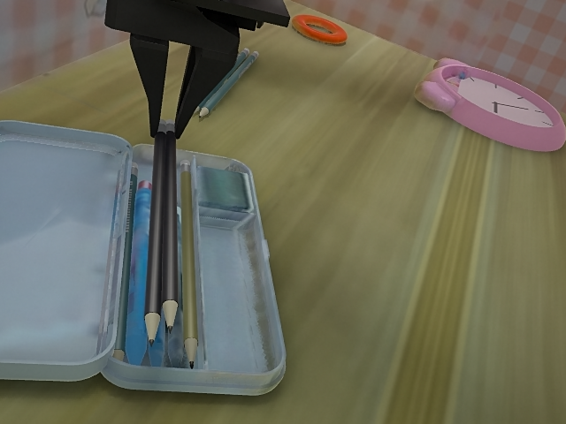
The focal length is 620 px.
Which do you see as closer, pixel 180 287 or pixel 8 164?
pixel 180 287

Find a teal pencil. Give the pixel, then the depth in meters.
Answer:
(234,77), 0.612 meters

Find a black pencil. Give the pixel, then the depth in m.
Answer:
[169,216], 0.324 m

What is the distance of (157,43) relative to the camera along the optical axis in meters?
0.331

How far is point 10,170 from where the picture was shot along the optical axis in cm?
39.6

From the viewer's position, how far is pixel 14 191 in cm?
38.1

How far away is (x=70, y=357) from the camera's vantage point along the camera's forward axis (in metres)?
0.294

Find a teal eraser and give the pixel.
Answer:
(231,193)

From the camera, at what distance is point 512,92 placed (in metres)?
0.822

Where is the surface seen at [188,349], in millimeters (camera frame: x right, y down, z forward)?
(-47, 68, 312)

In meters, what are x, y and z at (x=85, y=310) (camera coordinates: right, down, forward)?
(-0.100, 0.050, 0.319)

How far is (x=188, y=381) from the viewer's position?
0.980 feet

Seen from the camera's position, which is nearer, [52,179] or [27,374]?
[27,374]

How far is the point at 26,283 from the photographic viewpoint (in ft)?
1.062

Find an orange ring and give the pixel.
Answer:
(302, 20)

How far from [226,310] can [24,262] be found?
0.365 ft

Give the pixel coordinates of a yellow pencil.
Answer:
(187, 259)

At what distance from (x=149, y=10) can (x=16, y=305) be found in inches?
6.43

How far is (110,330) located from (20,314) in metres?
0.044

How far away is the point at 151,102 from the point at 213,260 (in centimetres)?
10.2

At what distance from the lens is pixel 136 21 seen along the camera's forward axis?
1.071 feet

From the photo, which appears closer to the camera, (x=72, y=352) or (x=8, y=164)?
(x=72, y=352)
